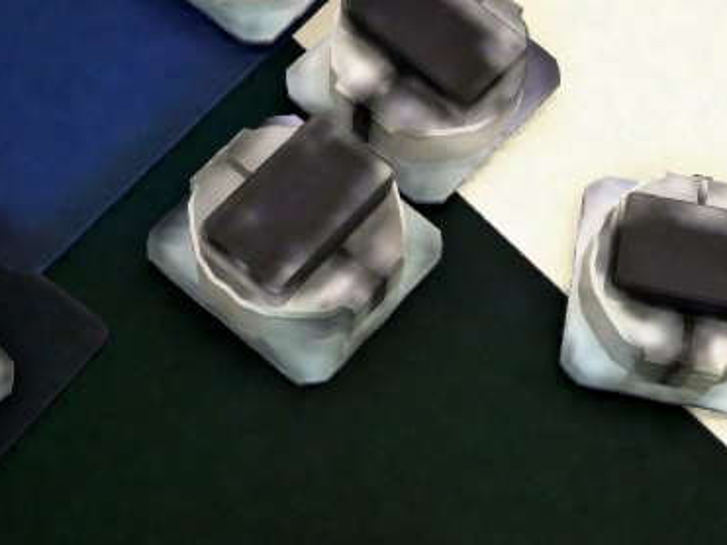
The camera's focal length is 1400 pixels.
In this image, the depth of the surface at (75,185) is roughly 31.1 cm.
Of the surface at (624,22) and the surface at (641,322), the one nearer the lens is the surface at (641,322).
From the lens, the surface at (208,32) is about 32.8 cm away.
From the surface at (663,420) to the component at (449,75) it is 8.8 cm.
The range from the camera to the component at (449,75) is 30.0 cm.
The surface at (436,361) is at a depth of 30.4 cm.
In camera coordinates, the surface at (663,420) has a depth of 30.2 cm.
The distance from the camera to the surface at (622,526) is 29.2 cm.
